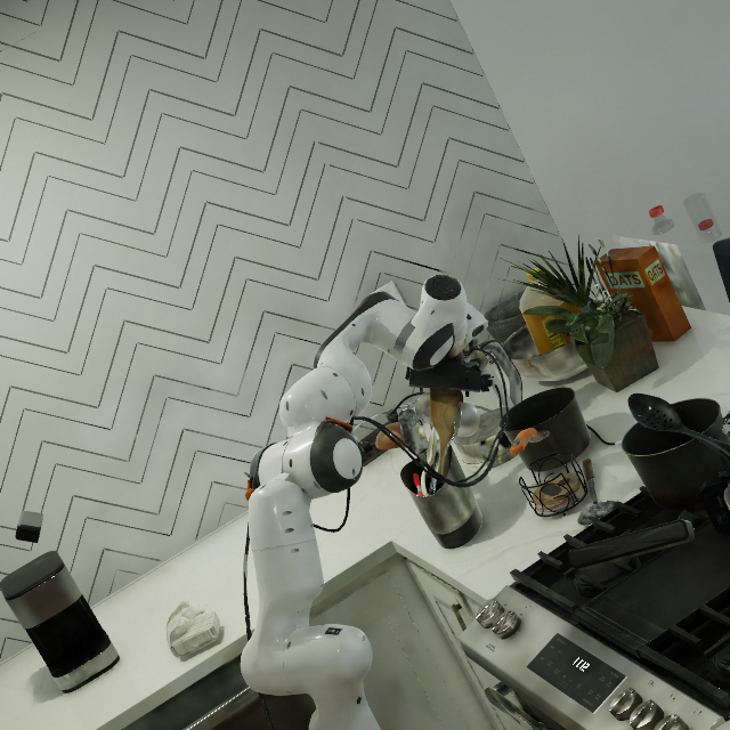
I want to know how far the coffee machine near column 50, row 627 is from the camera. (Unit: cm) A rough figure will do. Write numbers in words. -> three hundred ninety-eight centimetres
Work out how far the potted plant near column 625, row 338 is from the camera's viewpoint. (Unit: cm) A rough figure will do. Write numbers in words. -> three hundred ninety-five centimetres
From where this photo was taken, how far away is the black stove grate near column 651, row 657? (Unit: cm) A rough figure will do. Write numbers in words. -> two hundred eighty-six centimetres
